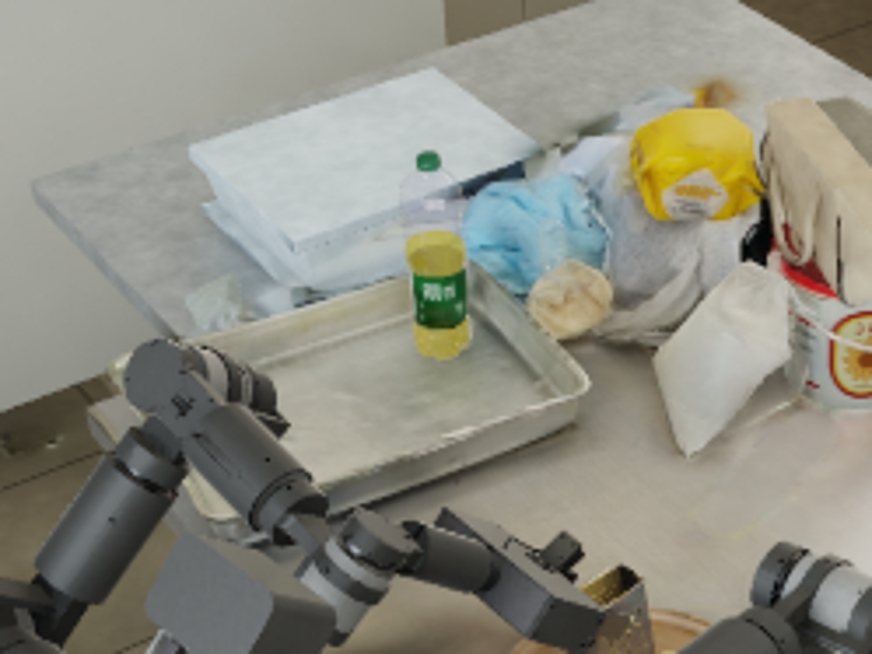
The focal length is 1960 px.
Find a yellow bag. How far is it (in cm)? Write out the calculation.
Pixel: (688, 162)
Endpoints: (637, 180), (752, 151)
Size in pixels = sqrt((752 - 637)^2 + (180 - 151)^2) = 119 px
Actual size ≈ 14.5 cm
Distance = focal length * actual size / size in pixels = 1960 * 14.5 / 119 = 238.8 cm
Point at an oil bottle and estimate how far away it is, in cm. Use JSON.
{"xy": [439, 243], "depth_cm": 226.2}
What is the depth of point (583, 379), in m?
2.243
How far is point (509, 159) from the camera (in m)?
2.739
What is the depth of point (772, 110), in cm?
223.7
